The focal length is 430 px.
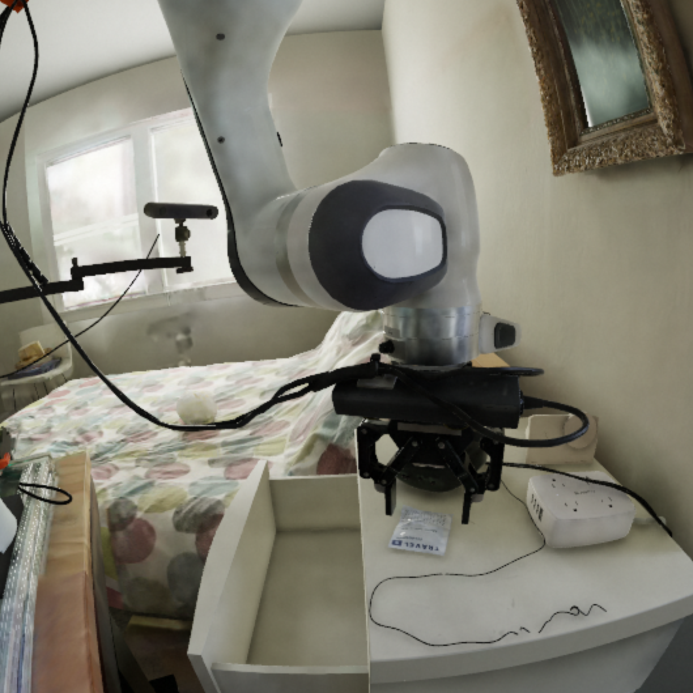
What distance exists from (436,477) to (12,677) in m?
0.476

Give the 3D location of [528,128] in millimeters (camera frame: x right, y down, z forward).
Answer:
(374, -452, 759)

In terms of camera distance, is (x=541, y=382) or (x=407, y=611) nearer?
(x=407, y=611)

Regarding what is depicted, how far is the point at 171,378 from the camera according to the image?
209.8 centimetres

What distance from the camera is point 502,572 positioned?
359mm

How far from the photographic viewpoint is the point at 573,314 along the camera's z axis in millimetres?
698

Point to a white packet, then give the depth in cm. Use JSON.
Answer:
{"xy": [416, 535], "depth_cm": 42.3}

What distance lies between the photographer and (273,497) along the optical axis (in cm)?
71.1

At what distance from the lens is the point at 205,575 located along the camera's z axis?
16.60 inches

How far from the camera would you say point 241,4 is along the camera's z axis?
0.687 feet

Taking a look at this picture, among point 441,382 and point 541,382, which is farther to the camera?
point 541,382

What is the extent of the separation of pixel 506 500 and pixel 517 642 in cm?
22.0

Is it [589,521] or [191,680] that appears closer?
[589,521]

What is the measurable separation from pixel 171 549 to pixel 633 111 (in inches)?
45.73

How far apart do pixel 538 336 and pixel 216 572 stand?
760 mm

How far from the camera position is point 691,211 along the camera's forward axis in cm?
36.8

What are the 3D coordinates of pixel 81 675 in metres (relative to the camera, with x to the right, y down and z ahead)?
(-0.202, 0.247, 0.215)

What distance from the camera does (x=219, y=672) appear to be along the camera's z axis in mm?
322
